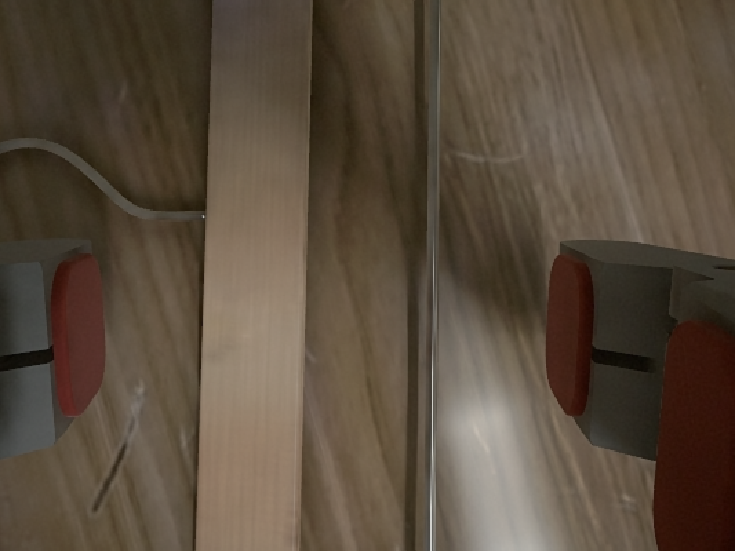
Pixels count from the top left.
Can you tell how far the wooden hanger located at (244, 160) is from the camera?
16.7 cm
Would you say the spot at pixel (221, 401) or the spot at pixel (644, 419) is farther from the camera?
the spot at pixel (221, 401)
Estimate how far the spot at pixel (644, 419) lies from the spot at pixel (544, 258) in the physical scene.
8.1 cm
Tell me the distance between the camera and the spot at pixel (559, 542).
17.7 cm
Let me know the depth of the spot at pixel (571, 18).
18.6 cm
